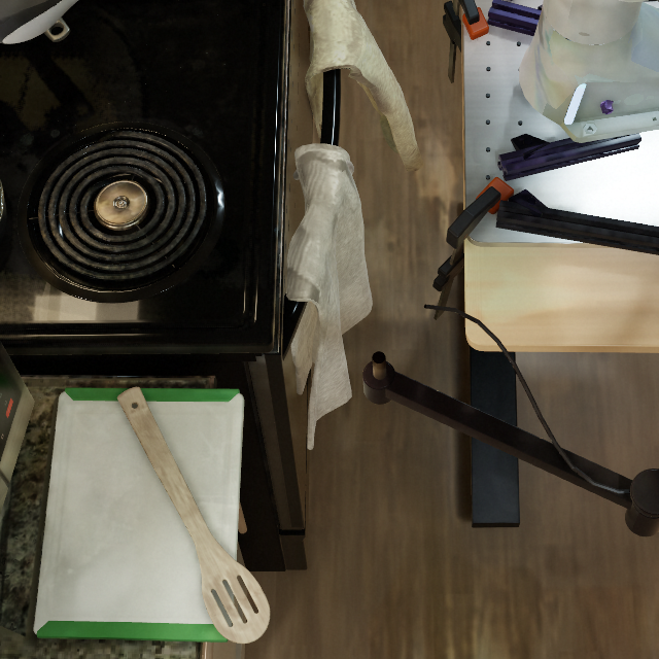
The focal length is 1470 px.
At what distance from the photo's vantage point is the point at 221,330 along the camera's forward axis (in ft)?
5.17

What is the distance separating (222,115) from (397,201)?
3.356ft

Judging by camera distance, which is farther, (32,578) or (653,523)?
(32,578)

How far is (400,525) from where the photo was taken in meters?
2.43

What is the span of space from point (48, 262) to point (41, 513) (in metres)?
0.28

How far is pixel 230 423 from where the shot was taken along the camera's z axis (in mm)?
1585

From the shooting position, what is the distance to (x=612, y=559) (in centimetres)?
239.2

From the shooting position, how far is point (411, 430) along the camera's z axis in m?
2.50

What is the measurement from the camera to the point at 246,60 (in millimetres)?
1735

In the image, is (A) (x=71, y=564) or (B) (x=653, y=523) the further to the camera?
(A) (x=71, y=564)

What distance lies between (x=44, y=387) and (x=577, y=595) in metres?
1.10

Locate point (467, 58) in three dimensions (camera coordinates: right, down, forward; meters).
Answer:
(0.177, -0.347, 1.879)

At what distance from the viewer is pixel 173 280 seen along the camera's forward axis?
1.61m

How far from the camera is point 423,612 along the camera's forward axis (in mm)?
2364

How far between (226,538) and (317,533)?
90.8cm

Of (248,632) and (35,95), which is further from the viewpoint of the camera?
(35,95)

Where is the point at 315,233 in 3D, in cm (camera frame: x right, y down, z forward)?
(-1.6, -11.1, 169.5)
